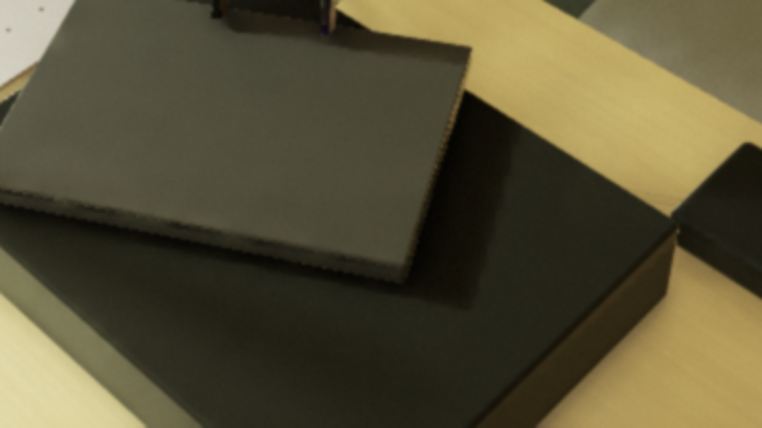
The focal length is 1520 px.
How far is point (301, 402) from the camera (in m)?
1.02
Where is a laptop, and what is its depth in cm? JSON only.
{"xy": [268, 87], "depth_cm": 120.4}
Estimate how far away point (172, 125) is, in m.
1.18
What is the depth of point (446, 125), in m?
1.17
